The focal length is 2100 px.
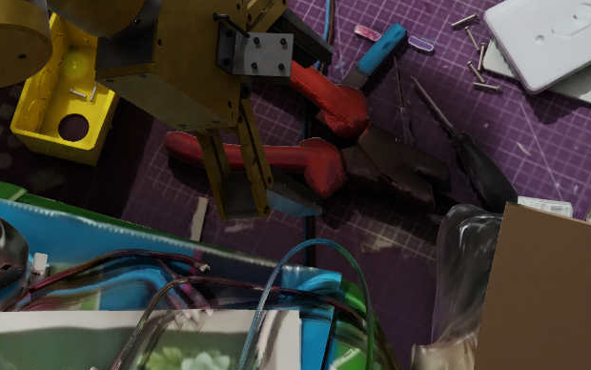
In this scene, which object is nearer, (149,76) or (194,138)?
(149,76)

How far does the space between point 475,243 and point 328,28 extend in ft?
0.728

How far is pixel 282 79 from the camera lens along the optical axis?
124.4 centimetres

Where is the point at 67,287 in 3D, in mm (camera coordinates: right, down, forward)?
(-157, 70, 1445)

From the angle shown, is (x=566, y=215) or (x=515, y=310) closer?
(x=515, y=310)

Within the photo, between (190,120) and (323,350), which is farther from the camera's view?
(323,350)

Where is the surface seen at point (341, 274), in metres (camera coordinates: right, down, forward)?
(0.033, 0.064, 1.497)

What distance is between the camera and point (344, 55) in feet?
5.134

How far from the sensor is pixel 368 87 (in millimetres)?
1554

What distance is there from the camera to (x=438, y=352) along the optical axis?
1423 mm

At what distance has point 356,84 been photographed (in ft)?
5.074

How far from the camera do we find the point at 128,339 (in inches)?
55.23

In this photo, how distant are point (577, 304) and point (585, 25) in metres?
0.330

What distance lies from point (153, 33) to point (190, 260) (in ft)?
0.964

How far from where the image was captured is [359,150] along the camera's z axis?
1508 mm

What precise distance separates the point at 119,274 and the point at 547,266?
0.325 metres

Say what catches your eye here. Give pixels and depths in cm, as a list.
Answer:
- cover plate [590, 7]: 154.7 cm
- red handled pliers [320, 168]: 150.2 cm

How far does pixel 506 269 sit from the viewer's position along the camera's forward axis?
1.280 meters
